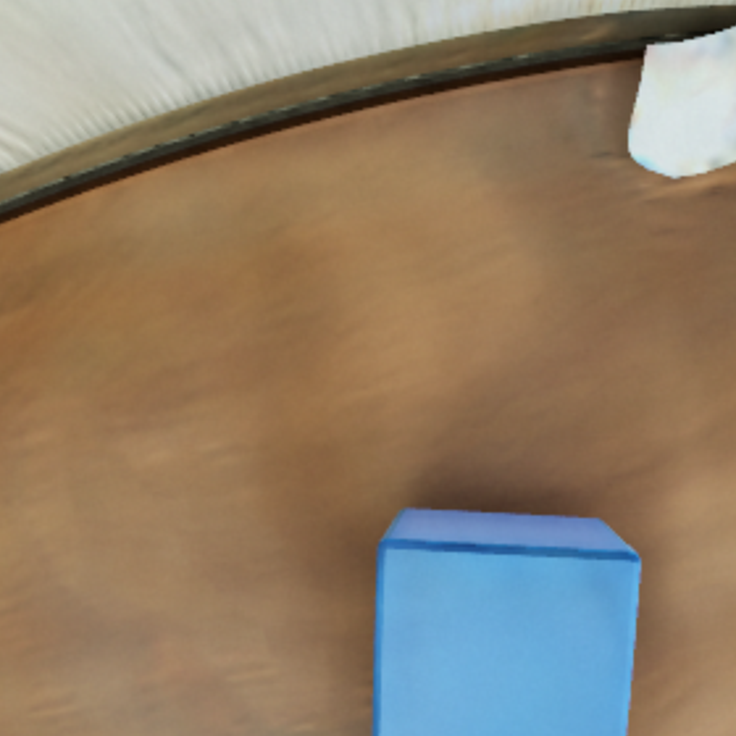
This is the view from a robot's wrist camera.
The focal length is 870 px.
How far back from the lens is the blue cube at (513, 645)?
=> Depth: 9 cm.
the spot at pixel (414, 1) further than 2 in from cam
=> Yes
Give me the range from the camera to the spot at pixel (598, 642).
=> The camera is 9 cm from the spot at pixel (598, 642).
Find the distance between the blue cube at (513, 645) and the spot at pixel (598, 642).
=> About 1 cm apart.
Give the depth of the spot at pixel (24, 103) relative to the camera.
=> About 11 cm from the camera.
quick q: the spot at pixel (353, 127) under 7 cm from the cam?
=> No
